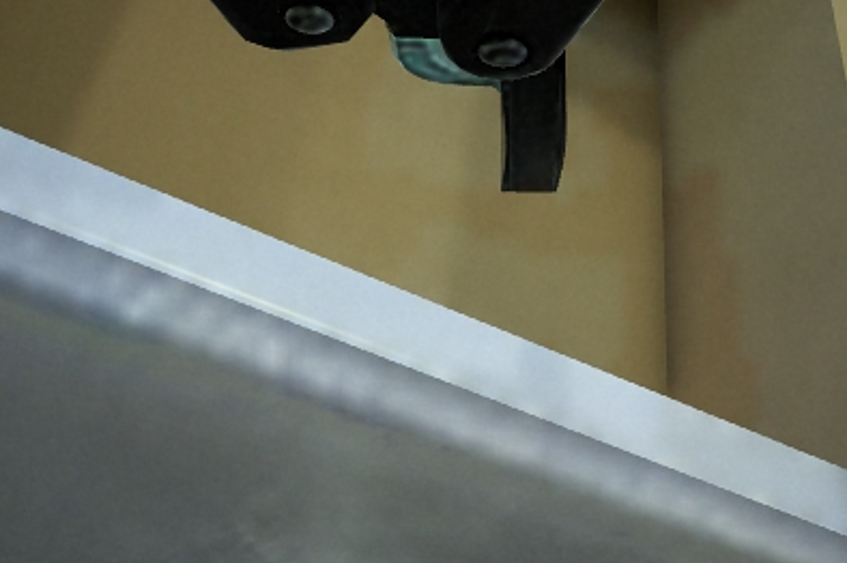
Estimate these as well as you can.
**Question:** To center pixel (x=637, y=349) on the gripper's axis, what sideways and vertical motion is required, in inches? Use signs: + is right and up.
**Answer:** [0.7, 1.6]

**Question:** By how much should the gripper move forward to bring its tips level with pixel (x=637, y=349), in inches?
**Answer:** 10.1

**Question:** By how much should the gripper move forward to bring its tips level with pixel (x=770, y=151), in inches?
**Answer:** 8.9

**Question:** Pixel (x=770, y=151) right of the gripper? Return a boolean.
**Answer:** True

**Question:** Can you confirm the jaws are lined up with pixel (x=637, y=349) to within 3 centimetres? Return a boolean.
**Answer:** False

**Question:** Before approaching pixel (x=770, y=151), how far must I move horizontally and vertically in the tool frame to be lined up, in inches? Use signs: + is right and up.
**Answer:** [2.4, 4.0]

